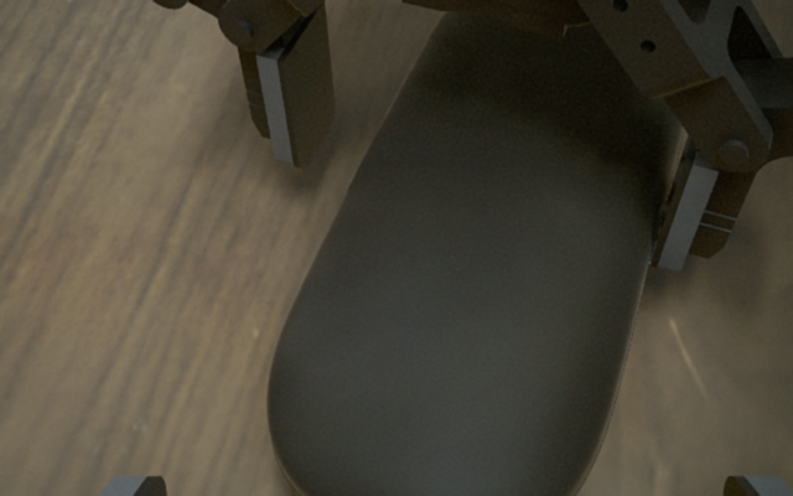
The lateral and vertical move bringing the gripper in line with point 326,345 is 1 inch left and 1 inch up.
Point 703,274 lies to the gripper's right.
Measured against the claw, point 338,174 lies left.
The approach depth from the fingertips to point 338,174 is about 4 inches.
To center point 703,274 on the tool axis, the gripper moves 3 inches to the right and 1 inch up.
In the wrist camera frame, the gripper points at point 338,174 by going up.
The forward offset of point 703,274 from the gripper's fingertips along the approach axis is 3 inches.
